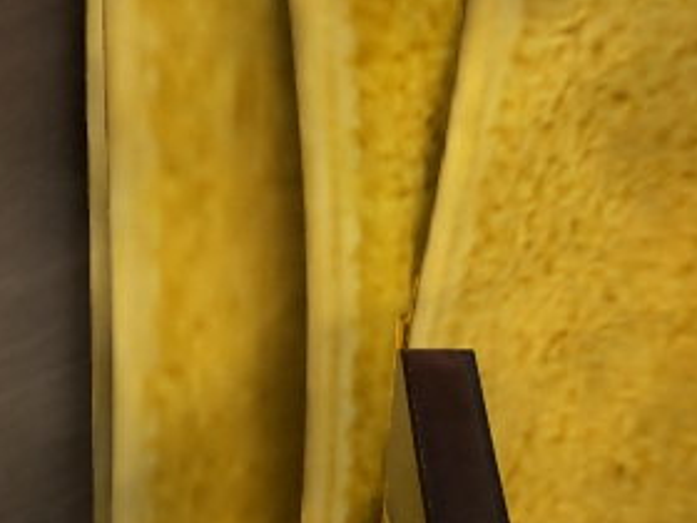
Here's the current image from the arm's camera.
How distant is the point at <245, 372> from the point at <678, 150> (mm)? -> They're about 53 mm apart.
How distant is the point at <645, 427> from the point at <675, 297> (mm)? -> They're about 19 mm apart.
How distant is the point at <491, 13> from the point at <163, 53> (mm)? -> They're about 32 mm apart.
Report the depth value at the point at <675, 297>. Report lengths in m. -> Looks like 0.170 m.
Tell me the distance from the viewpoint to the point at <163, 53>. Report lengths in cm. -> Depth: 14.4 cm.
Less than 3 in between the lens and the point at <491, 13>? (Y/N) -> N
